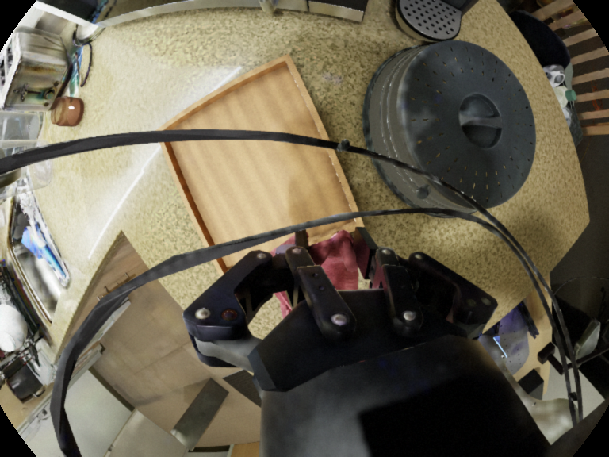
Query: In this picture, how far from the camera is the gray microwave cover at pixel (487, 125)?
Options: 8 inches | 14 inches
Result: 8 inches
Query: In this picture, how far from the camera is the point at (457, 51)?
Options: 7 inches | 33 inches | 71 inches | 16 inches
Result: 7 inches
Query: In this picture, how far from the camera is the point at (509, 71)?
Options: 5 inches | 7 inches | 4 inches
Result: 7 inches
Query: In this picture, how far from the camera is the point at (32, 238)?
Options: 25 inches | 15 inches
Result: 15 inches
Query: In this picture, how far from the camera is the point at (197, 422)?
Options: 24 inches | 48 inches
Result: 48 inches
